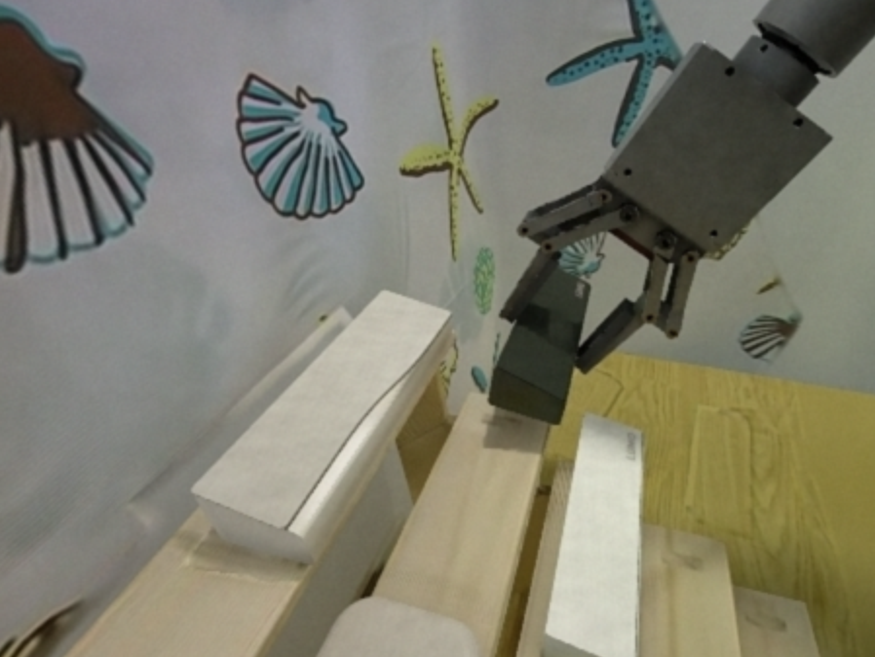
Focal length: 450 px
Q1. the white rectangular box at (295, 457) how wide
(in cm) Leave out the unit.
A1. 5.7

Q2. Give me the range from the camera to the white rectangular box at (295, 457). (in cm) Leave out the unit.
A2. 19.9

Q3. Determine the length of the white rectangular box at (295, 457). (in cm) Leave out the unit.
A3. 15.8

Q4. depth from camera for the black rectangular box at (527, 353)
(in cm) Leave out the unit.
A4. 30.1

